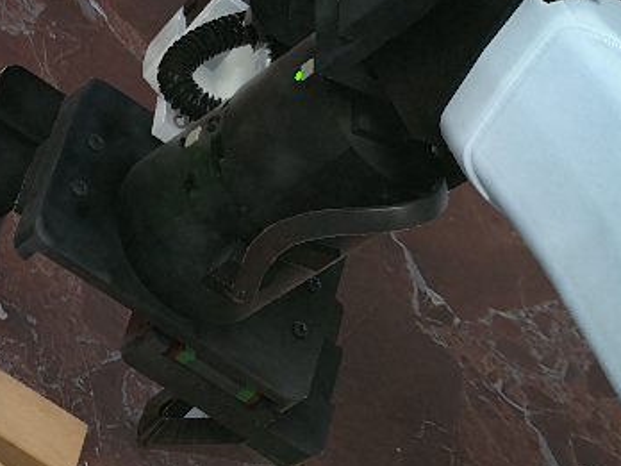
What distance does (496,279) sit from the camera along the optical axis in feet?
4.182

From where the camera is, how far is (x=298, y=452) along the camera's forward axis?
985mm

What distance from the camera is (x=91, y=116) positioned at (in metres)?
0.963

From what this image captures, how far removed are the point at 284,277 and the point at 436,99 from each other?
0.124 metres

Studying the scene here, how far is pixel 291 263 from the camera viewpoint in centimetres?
91.7

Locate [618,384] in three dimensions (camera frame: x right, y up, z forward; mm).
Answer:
(72, -36, 752)

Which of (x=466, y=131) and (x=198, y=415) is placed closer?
(x=466, y=131)

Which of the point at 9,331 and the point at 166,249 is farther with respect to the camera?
the point at 9,331

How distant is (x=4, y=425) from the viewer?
1.057m

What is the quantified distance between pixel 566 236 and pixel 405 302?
454mm

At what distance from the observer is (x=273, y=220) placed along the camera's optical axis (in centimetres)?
90.6

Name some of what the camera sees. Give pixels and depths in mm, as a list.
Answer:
- plain wood block [8,429]: 1057 mm

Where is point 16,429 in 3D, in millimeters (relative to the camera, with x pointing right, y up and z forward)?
(-98, -65, 1059)

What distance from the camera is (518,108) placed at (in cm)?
80.2

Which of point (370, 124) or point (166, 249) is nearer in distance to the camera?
point (370, 124)

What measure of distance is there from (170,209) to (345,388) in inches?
10.68

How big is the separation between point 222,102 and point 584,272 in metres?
0.222

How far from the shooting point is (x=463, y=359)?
1239 millimetres
